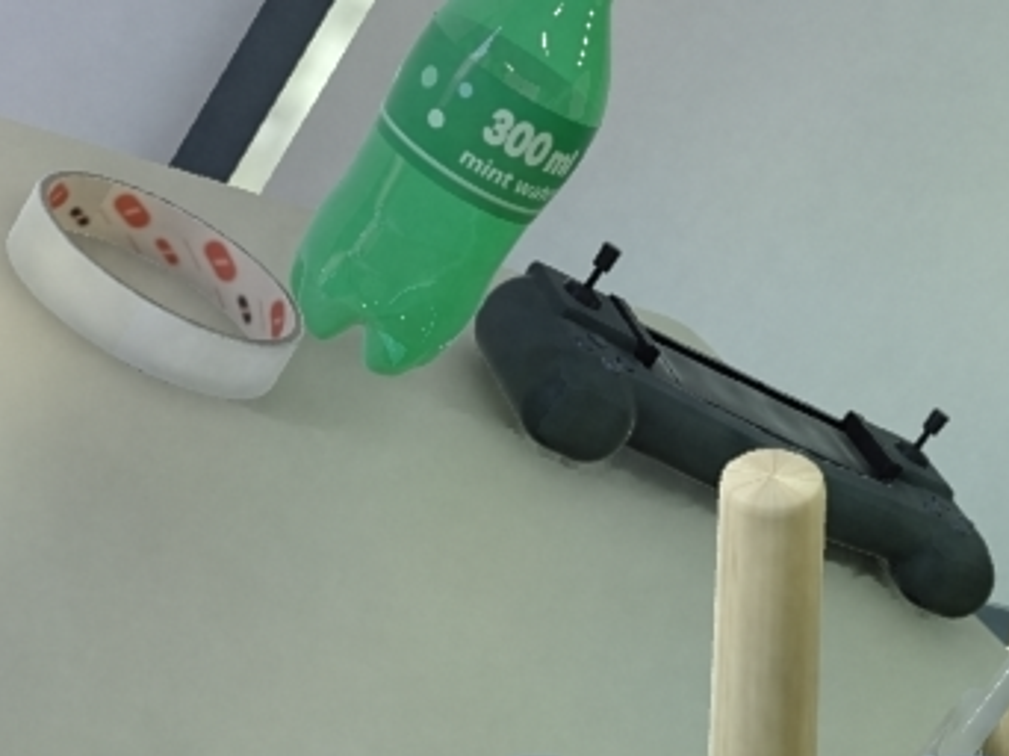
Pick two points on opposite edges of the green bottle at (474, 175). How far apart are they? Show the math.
Real span ≈ 5.7 cm
Opposite edges: (376, 118), (539, 214)
Span in the image = √((539 − 376)² + (214 − 118)²) = 189 px
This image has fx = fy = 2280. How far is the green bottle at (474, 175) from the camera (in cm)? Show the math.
Depth = focal length × real span / span in the image = 2280 × 5.7 / 189 = 68.8 cm
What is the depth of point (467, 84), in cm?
67.1
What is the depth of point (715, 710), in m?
0.094
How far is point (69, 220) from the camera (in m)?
0.664
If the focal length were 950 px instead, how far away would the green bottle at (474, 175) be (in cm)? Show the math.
Depth = focal length × real span / span in the image = 950 × 5.7 / 189 = 28.7 cm
